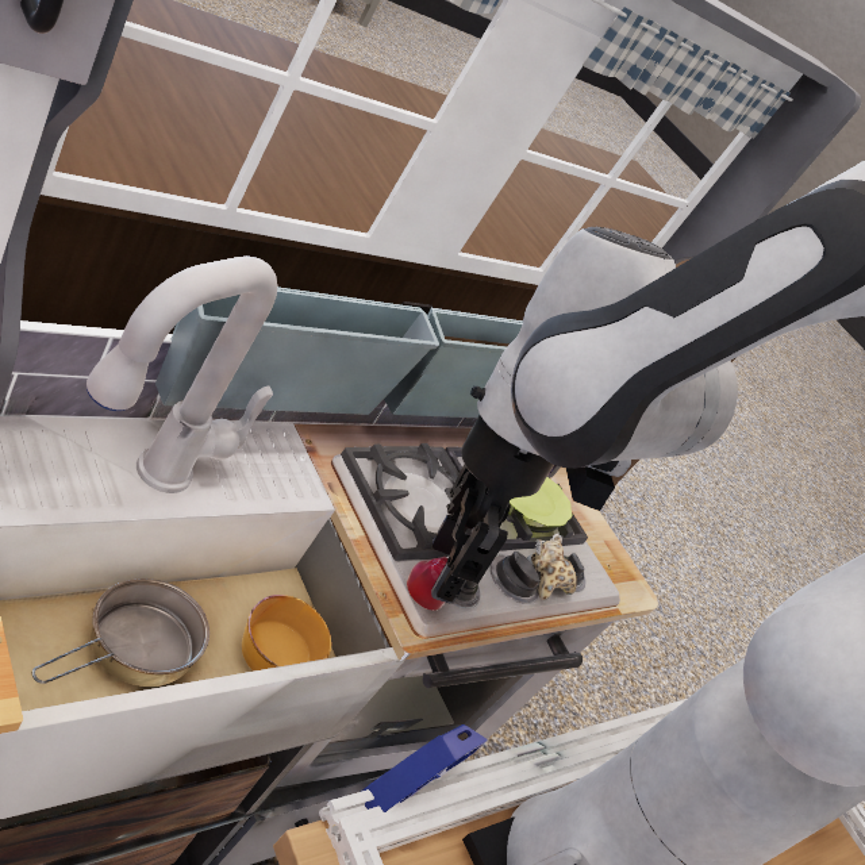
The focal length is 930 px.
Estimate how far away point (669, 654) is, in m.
1.93
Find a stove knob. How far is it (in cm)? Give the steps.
Pixel: (515, 576)
Edges: (502, 559), (535, 591)
Size in the image = √((535 − 502)² + (591 − 559)²) = 46 px
True size ≈ 4.5 cm
Distance from the camera = focal length × true size ÷ size in the image = 930 × 4.5 ÷ 46 = 91.0 cm
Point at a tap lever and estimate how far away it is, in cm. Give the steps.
Pixel: (237, 434)
Edges: (215, 444), (272, 393)
Size in the image = √((272 − 215)² + (444 − 393)²) = 76 px
True size ≈ 6.7 cm
Distance from the camera = focal length × true size ÷ size in the image = 930 × 6.7 ÷ 76 = 82.0 cm
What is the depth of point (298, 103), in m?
1.16
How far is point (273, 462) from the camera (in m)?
0.90
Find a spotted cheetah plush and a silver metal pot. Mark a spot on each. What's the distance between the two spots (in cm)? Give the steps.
Spotted cheetah plush: at (544, 558), depth ≈ 95.3 cm
Silver metal pot: at (153, 646), depth ≈ 80.5 cm
Difference in the image plane ≈ 35.8 cm
Depth difference = 95.3 − 80.5 = 14.8 cm
Total distance = √(difference in the image plane² + depth difference²) = √(35.8² + 14.8²) = 38.7 cm
